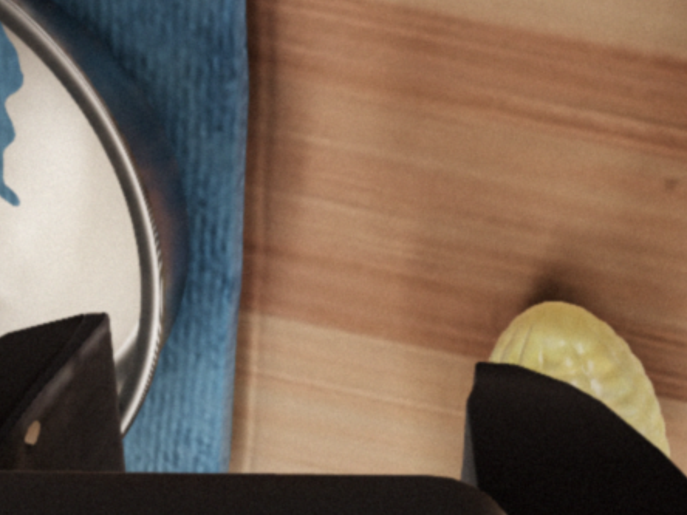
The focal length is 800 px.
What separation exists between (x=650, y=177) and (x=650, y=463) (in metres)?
0.085

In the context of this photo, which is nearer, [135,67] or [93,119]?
[93,119]

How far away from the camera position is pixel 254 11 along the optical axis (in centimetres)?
13.7

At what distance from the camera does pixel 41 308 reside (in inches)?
6.03

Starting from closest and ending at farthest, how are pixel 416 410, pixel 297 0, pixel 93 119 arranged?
pixel 93 119
pixel 297 0
pixel 416 410

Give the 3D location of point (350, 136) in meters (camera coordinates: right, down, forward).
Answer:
(0.001, -0.021, 0.142)

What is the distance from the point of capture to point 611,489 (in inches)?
2.39

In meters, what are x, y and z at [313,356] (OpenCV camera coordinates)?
(-0.006, 0.019, 0.157)

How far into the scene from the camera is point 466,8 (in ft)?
0.436

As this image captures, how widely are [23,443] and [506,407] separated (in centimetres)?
4.2

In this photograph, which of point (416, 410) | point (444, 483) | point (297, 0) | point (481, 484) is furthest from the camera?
point (416, 410)

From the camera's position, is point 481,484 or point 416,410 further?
point 416,410

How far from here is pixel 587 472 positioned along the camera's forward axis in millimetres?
63

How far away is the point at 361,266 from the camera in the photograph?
0.491ft

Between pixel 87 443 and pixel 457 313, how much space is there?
3.22 inches

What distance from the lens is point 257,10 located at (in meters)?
0.137

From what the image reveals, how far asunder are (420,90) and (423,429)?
6.6 cm

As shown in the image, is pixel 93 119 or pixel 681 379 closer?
pixel 93 119

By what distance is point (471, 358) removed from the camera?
153mm

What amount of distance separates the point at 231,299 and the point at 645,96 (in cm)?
8.1

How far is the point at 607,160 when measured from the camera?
13.8 cm

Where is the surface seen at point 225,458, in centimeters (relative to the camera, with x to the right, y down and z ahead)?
(-2.3, 3.9, 15.9)

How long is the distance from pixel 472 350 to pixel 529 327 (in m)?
0.027
